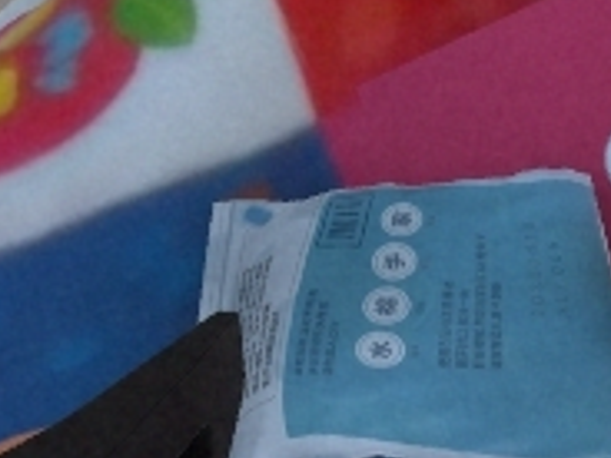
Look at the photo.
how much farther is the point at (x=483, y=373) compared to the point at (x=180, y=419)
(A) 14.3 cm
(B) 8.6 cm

(B)

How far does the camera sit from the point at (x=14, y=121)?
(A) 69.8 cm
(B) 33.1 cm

(B)

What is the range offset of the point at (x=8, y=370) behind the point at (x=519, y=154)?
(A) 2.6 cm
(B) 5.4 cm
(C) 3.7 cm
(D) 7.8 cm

(C)

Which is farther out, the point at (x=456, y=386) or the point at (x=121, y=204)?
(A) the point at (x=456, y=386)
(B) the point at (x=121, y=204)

(B)

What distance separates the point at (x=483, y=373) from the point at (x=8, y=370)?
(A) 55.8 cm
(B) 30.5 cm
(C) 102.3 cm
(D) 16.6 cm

(D)

